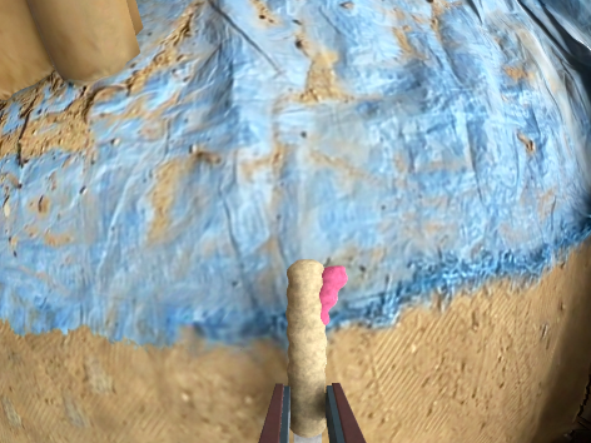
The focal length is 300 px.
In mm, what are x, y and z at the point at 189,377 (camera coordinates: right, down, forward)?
(-64, 97, 160)

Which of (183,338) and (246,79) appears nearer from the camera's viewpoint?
(183,338)

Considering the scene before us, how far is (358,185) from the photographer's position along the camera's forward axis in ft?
0.667

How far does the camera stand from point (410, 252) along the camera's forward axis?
19.6 centimetres

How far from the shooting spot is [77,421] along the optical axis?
5.55 inches

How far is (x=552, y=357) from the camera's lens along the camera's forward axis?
19.7 centimetres

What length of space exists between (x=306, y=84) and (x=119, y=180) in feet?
0.521

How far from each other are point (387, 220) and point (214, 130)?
137mm

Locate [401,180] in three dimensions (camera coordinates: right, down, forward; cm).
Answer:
(7.8, -2.9, 20.9)

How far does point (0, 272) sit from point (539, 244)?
1.521ft

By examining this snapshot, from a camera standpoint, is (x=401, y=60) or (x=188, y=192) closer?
(x=188, y=192)

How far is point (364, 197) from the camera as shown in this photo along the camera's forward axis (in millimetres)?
202

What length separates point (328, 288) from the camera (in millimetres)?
151

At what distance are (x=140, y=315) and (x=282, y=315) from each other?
9.4cm

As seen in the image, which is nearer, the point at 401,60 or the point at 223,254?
the point at 223,254

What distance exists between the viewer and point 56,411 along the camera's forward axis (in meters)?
0.140

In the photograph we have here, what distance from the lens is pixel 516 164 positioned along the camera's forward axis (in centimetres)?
21.9

